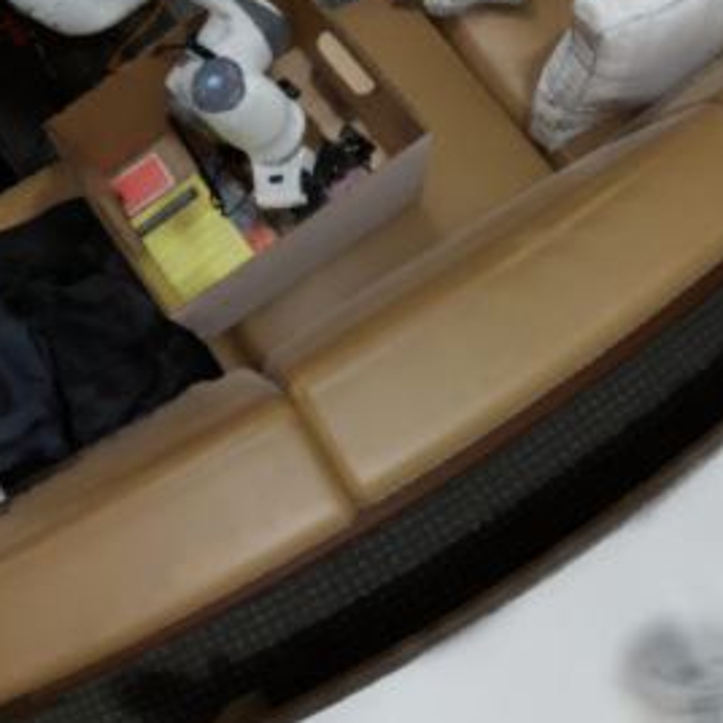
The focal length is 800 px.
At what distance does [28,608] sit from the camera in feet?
2.17

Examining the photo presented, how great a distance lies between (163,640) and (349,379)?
2.245ft

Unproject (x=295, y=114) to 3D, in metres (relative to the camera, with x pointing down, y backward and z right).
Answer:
(-0.291, -0.910, -0.074)

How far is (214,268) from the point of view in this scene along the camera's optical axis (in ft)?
3.73

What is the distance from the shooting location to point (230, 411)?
2.484 ft

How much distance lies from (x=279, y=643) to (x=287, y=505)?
2.889 feet

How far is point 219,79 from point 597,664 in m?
0.77

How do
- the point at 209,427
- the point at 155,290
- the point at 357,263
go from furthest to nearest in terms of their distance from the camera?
the point at 357,263 → the point at 155,290 → the point at 209,427

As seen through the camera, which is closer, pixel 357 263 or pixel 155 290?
pixel 155 290

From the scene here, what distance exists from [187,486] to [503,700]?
1.406 feet

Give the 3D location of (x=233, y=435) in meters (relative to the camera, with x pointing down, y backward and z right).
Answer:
(0.068, -0.718, -0.115)

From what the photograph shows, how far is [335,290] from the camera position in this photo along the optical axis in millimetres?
1193

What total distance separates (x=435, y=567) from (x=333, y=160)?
847 mm

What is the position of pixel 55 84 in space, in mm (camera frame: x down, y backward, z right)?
(-691, -1799, -754)

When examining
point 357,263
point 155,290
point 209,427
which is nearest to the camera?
point 209,427

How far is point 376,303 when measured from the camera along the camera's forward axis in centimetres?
80.5

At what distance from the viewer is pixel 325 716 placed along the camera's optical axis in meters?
0.83

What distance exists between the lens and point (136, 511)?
2.258 ft

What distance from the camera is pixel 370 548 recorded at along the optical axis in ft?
4.99

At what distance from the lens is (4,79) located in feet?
5.93

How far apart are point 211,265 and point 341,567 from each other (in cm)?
67.9

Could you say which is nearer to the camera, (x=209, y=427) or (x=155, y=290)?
(x=209, y=427)
